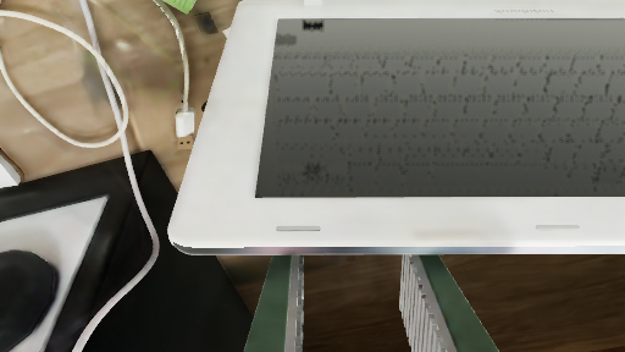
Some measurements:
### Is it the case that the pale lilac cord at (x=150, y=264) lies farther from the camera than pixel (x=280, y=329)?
Yes.

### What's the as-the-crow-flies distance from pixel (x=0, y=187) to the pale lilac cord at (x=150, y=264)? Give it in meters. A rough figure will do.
0.17

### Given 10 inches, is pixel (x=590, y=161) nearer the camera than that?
Yes.

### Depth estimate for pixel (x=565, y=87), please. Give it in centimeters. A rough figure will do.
21

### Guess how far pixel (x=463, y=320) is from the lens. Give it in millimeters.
118

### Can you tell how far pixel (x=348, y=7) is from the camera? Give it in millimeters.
282

